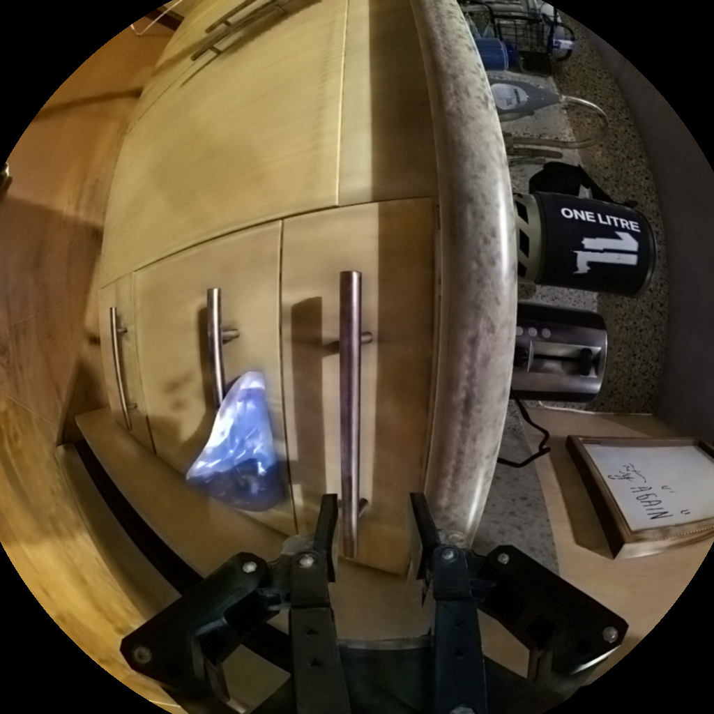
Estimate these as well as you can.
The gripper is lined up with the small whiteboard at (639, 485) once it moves 0.416 m to the right and 0.135 m down.
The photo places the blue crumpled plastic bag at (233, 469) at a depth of 0.207 m.
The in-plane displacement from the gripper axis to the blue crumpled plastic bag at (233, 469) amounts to 0.113 m to the left and 0.037 m down.
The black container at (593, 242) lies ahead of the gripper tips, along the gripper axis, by 0.080 m.
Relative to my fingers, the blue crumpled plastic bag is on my left.
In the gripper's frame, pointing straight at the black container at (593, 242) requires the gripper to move up.
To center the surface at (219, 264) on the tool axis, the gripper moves 0.134 m to the left and 0.140 m up.
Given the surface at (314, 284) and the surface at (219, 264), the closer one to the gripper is the surface at (314, 284).
